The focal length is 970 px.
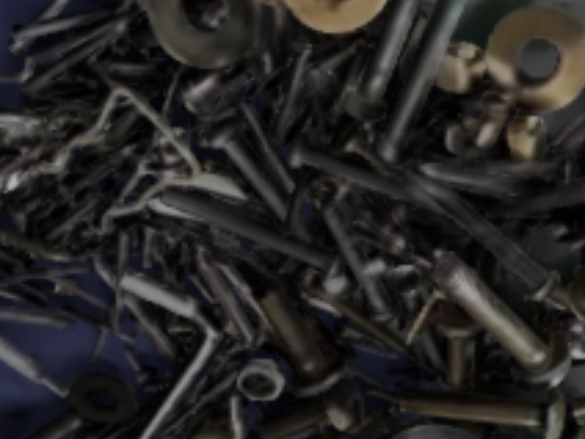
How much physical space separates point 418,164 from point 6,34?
2.68 inches

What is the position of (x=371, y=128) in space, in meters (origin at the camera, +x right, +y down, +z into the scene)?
(0.013, -0.015, 0.158)

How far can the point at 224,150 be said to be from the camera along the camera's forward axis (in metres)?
0.164

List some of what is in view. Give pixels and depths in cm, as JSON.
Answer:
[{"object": "bolt", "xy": [542, 363], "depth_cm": 17.4}, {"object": "golden washer", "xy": [564, 28], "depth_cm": 14.5}]

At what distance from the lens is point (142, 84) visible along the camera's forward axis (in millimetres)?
161

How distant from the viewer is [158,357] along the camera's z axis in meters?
0.200

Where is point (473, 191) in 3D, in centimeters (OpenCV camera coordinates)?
(3.1, -0.5, 16.5)

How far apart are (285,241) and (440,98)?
37 millimetres

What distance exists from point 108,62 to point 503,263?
72mm

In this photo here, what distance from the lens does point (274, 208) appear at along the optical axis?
0.556 ft

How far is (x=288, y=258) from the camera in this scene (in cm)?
17.9

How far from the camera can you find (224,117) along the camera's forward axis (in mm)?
162

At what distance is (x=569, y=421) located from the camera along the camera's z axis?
0.189 meters

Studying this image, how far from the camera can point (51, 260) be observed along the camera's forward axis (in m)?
0.188
